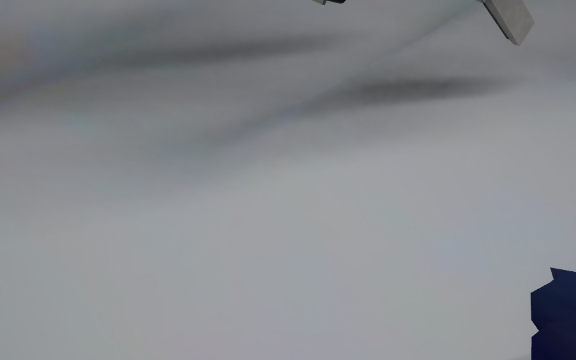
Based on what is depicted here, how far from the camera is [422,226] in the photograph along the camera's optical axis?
1141mm

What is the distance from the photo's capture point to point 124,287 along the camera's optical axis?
1.143 metres

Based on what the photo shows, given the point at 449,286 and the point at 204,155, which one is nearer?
the point at 449,286

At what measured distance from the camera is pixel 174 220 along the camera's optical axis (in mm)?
1161

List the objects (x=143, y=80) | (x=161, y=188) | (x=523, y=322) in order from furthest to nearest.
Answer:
1. (x=143, y=80)
2. (x=161, y=188)
3. (x=523, y=322)

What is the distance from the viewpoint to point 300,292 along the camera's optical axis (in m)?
1.129

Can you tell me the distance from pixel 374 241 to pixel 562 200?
3.29 inches

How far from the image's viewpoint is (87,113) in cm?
122.5

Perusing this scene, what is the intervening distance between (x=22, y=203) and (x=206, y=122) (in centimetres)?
10.2

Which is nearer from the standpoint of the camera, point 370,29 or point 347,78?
point 347,78

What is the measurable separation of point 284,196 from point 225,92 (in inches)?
4.08

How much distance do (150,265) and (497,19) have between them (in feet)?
0.614

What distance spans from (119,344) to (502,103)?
212 mm

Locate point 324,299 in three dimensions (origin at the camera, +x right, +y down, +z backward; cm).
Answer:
(1.6, 5.1, -112.5)

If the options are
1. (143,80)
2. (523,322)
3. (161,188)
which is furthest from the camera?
(143,80)

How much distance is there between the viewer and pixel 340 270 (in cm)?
113.1

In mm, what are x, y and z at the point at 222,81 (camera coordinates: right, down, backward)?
(-31, -47, -1254)

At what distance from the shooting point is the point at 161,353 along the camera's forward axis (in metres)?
1.123

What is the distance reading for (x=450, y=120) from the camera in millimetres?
1186

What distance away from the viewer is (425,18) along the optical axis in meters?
1.300

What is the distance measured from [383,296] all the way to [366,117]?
10.2 centimetres

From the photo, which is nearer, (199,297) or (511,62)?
(199,297)

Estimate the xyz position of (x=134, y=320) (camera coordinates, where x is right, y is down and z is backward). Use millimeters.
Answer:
(-66, 61, -1133)
